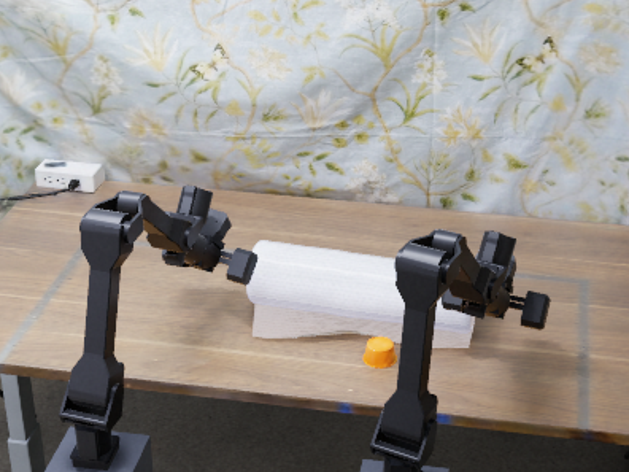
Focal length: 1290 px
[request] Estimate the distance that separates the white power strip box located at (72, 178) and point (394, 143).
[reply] 0.73 m
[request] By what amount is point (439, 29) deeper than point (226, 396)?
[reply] 0.38 m
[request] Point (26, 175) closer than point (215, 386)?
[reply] no
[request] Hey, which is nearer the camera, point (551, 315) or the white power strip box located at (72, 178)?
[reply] point (551, 315)
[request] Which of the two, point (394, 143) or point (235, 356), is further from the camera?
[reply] point (394, 143)
